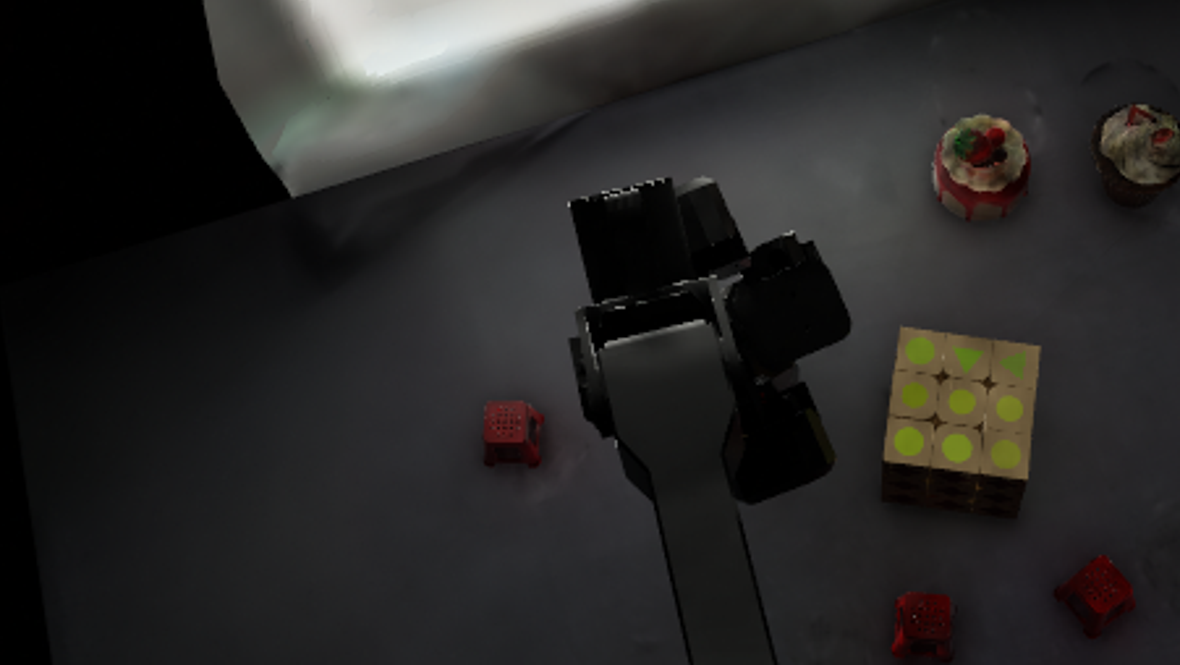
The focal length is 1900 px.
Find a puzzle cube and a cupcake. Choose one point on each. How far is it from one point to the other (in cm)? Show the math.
Puzzle cube: at (985, 399), depth ~ 117.3 cm
Cupcake: at (1128, 179), depth ~ 127.2 cm
Offset in the image plane ~ 17.5 cm
Depth offset = 127.2 - 117.3 = 9.9 cm
Straight-line distance = sqrt(offset in the image plane**2 + depth offset**2) = sqrt(17.5**2 + 9.9**2) = 20.1 cm
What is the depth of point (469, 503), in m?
1.26
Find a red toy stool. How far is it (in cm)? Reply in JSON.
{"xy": [537, 417], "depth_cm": 126.8}
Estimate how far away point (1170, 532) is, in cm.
121.5
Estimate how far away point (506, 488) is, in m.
1.26
